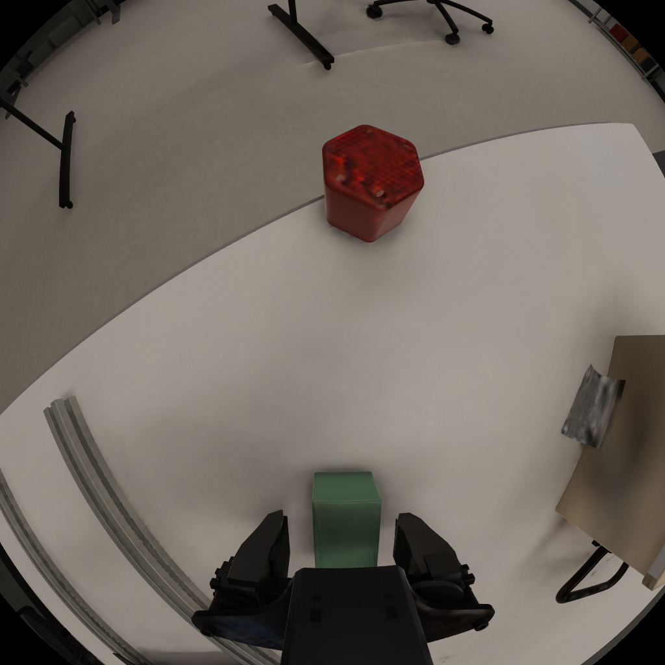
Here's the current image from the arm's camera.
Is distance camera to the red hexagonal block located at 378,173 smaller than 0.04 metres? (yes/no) No.
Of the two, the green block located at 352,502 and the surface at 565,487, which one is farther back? The surface at 565,487.
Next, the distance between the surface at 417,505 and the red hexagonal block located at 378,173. 0.164 metres.
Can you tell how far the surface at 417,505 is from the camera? 0.137 metres.
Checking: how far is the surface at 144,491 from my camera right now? 0.137 metres.
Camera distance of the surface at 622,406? 0.117 metres.
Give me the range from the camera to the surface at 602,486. 0.107 metres.
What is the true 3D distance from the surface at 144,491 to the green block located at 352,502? 0.132 metres.
